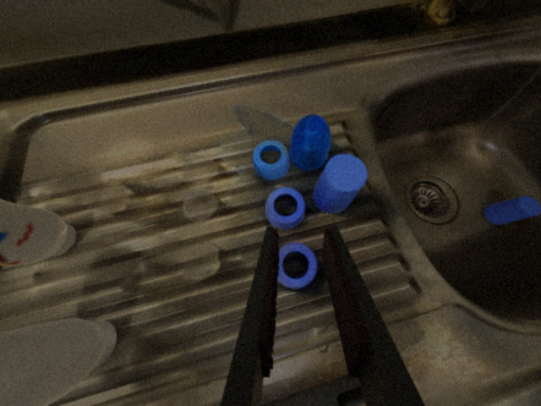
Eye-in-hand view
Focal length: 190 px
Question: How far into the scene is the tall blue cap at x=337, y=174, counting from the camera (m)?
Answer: 0.157 meters

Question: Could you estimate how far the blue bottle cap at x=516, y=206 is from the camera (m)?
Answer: 0.290 meters

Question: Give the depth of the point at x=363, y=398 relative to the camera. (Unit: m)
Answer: 0.142 meters

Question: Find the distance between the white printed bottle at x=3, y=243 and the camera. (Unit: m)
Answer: 0.170 meters

